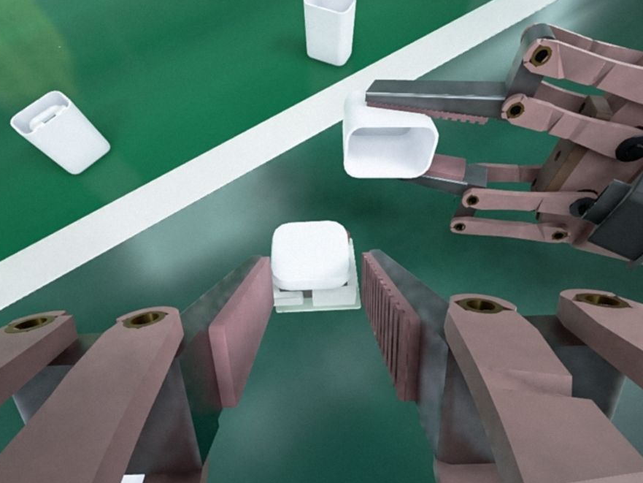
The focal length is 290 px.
how far forward along the gripper's axis is the white plastic shell @ (374, 134) relative to the finger tips
Roughly is fine. -> Around 9 cm.
Quick one: in the hand's frame, is the white plastic shell @ (374, 134) up or down from the tool line, and how far? Roughly is fine. -> Up 6 cm.
The white plastic shell @ (374, 134) is on the left or the right of the end effector? -> Right.
